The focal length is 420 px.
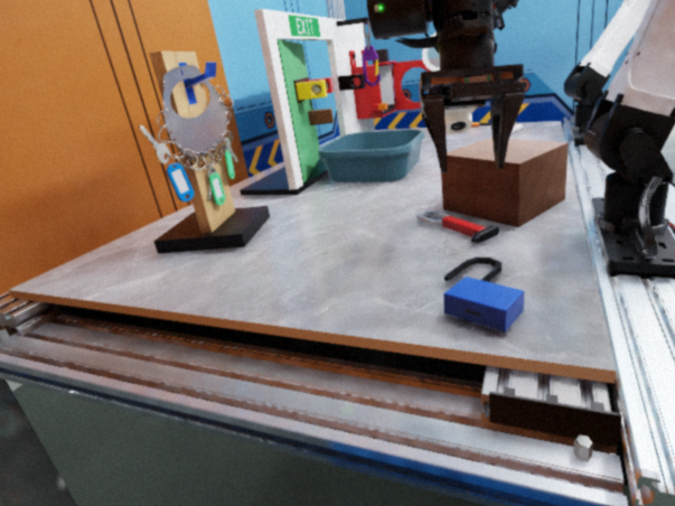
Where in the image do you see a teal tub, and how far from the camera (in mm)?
(383, 155), 769 mm

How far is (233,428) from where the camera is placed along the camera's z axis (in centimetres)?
40.4

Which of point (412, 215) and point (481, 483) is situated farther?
point (412, 215)

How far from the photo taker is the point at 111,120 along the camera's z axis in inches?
29.73

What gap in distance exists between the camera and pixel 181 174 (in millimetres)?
536

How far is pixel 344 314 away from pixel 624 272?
28.9 cm

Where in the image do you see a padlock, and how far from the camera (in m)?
(496, 314), 0.341 m

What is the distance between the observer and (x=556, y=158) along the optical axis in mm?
549

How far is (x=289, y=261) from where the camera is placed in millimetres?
550

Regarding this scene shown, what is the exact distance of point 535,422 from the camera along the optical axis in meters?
0.303

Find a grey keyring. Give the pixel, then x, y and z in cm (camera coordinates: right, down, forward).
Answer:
(194,137), at (-18.5, -15.7, 57.2)

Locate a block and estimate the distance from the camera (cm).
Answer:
(477, 180), 55.8 cm

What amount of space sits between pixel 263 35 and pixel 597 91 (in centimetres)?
72.5

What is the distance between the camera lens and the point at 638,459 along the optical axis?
9.16 inches

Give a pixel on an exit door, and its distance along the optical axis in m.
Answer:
[275,55], 0.722 m

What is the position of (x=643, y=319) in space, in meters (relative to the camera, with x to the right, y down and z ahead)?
(0.266, 0.057, 0.334)

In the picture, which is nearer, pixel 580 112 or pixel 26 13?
pixel 26 13

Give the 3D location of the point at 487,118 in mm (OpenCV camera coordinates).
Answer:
(508, -454, 1307)

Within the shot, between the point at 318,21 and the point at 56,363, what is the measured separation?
751 millimetres

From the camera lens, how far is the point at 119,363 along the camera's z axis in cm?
48.8

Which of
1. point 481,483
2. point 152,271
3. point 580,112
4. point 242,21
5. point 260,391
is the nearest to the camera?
point 481,483

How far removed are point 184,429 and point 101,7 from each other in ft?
3.808
